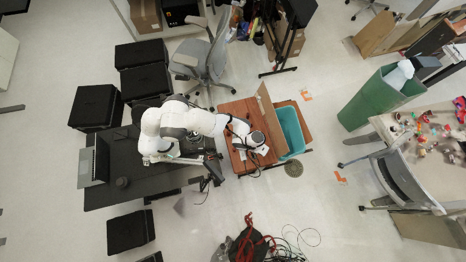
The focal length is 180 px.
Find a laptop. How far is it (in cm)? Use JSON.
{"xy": [98, 168], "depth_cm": 120.9}
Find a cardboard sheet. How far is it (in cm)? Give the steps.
Location: (275, 128)
Opposite edges: (259, 87), (283, 155)
Size in pixels = √((283 − 259)² + (155 − 87)²) = 72 px
Real size ≈ 59.7 cm
Depth = focal length × real size / size in pixels = 180 × 59.7 / 72 = 149.2 cm
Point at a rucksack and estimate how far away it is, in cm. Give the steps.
Location: (241, 247)
Opposite edges: (228, 259), (260, 233)
Size in pixels = √((260 − 228)² + (259 − 233)²) = 41 px
Real size ≈ 39.2 cm
Depth = focal length × real size / size in pixels = 180 × 39.2 / 41 = 172.1 cm
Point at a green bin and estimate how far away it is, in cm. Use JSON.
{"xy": [400, 89], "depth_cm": 158.1}
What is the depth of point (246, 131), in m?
1.010
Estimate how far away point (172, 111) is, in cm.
76.4
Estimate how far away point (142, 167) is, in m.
1.360
